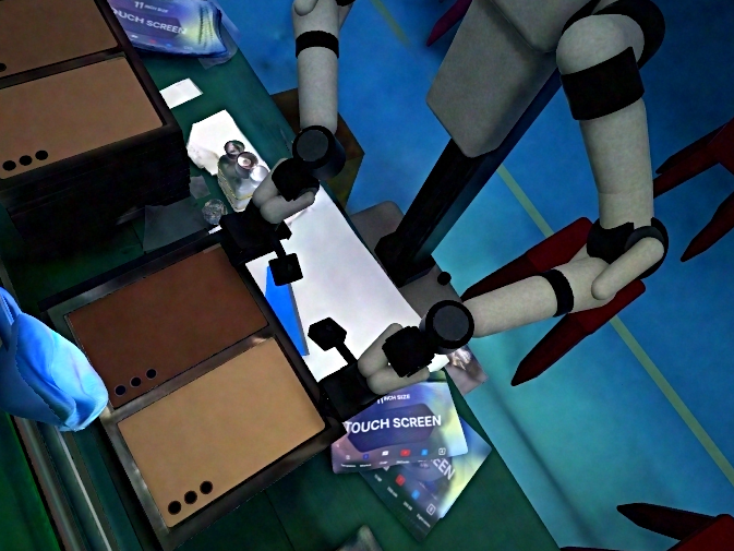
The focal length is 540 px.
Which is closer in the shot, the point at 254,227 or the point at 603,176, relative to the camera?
the point at 603,176

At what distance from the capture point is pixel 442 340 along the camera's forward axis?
0.685 meters

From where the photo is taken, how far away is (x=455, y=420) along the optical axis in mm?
1018

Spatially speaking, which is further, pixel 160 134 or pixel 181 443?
pixel 160 134

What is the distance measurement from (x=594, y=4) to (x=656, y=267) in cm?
36.3

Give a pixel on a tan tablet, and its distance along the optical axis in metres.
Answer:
[215, 434], 0.802 metres

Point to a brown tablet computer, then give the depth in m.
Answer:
[212,313], 0.871 m

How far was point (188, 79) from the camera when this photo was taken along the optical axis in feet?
3.994

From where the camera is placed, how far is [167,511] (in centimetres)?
75.2

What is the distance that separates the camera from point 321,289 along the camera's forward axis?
1068 millimetres

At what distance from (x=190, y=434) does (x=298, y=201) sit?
0.377 meters

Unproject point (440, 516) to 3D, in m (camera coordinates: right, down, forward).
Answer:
(0.127, 0.418, 0.943)

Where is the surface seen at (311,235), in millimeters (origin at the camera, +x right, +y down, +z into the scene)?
(-115, -83, 1116)

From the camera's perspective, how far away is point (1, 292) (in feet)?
2.214

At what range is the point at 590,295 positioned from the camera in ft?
2.364

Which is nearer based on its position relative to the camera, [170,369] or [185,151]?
[170,369]

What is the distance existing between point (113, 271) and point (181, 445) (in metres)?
0.327

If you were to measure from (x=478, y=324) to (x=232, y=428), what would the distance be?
0.397 meters

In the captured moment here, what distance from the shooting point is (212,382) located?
82.9 cm

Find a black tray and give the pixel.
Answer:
(336, 432)
